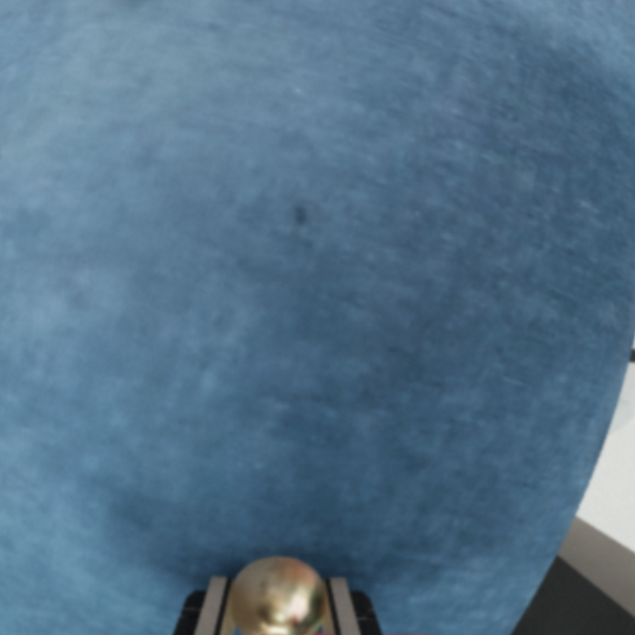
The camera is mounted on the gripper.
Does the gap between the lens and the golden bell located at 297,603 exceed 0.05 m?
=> yes
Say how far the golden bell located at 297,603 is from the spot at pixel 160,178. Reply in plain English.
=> Around 0.137 m.
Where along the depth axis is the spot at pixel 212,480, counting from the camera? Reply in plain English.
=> Around 0.126 m.
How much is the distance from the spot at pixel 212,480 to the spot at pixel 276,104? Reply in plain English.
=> Best guess: 0.123 m.
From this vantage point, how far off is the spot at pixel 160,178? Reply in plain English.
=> 0.126 m.
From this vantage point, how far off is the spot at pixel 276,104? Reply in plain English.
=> 0.130 m or so.
